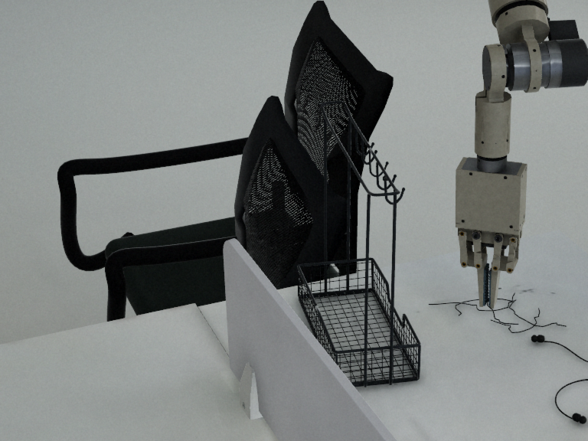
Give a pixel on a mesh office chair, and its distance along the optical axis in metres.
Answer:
(271,119), 2.545 metres

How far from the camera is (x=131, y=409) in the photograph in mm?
1843

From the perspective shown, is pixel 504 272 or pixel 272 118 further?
pixel 272 118

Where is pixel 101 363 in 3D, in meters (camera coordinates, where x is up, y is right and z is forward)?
(-0.195, -0.263, 1.944)

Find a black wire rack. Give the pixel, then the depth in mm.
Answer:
(366, 342), 1835 mm

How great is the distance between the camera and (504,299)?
206.4 centimetres

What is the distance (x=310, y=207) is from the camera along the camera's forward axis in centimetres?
226.5

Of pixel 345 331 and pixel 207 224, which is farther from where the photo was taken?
pixel 207 224

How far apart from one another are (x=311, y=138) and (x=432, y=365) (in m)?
1.095

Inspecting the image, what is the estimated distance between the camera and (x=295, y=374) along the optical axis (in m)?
1.635

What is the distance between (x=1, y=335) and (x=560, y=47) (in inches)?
83.31

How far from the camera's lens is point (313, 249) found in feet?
7.234

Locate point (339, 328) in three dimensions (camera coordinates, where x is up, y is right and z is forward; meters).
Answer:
(-0.153, 0.064, 2.007)

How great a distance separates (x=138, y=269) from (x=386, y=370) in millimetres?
1087

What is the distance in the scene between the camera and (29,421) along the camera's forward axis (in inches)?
71.83

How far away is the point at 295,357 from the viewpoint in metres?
1.622

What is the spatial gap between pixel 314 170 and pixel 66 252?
3.248 feet

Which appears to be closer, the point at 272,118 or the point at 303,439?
the point at 303,439

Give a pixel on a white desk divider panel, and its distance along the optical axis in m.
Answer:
[318,400], 1.574 m

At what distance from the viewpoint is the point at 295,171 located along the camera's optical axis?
2.367 metres
